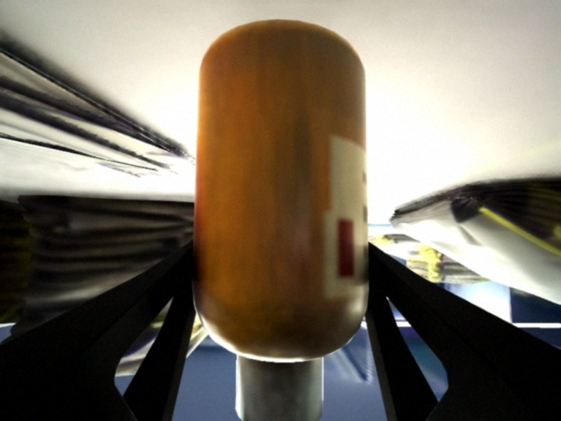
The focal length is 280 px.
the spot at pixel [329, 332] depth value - 8.2 centimeters.
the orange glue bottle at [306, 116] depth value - 8.2 centimeters.
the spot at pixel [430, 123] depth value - 25.4 centimeters.
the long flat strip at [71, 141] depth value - 23.5 centimeters.
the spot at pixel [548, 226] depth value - 43.7 centimeters.
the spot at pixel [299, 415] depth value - 9.2 centimeters.
